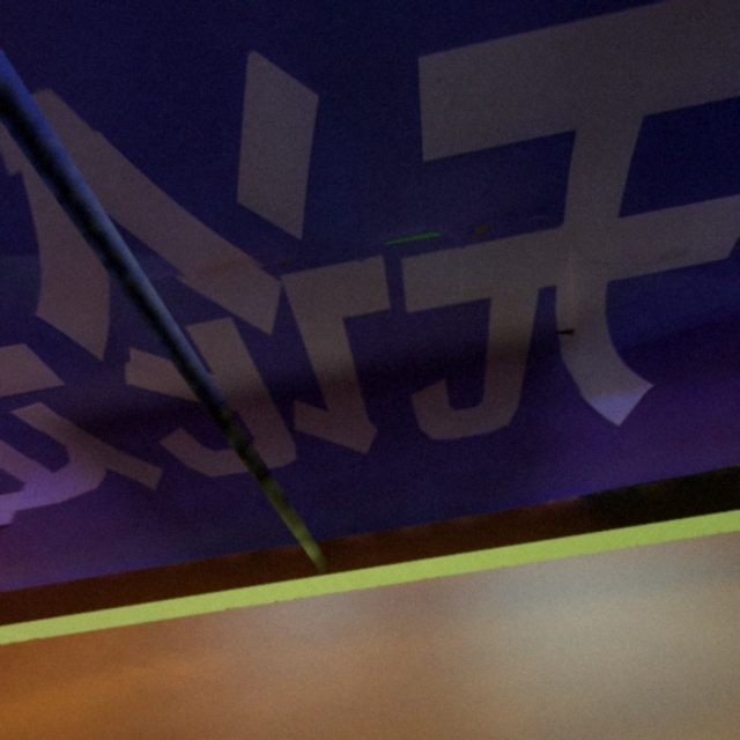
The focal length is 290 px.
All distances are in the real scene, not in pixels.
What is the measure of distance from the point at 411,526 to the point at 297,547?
0.422 meters

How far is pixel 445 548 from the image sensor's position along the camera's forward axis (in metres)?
0.978

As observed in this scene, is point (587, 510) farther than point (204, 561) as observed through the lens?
No

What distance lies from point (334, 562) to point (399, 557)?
0.739 feet

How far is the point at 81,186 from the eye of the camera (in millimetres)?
336

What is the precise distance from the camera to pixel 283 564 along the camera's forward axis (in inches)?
40.31

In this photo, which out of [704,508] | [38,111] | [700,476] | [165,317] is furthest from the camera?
[700,476]

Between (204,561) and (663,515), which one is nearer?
(663,515)

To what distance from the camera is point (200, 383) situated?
1.632ft

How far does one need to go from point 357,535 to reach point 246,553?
420 millimetres

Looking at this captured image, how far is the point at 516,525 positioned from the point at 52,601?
169.5 cm

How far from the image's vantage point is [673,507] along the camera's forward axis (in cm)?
95.9

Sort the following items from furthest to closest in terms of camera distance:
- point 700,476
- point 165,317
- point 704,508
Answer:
1. point 700,476
2. point 704,508
3. point 165,317

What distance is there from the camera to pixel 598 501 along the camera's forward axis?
3.316ft

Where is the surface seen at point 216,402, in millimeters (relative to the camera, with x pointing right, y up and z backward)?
(-280, -60, -529)

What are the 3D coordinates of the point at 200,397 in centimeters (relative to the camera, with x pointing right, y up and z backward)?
(-29.9, -4.8, -51.1)

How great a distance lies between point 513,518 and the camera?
3.325ft

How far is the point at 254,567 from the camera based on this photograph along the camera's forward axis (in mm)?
1034

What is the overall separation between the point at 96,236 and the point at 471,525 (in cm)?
119.4

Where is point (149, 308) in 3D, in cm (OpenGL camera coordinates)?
(-31.6, 8.9, -41.5)

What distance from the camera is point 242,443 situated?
59.4 centimetres

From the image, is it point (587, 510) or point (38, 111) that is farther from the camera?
point (587, 510)

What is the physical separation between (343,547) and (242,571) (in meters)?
0.371
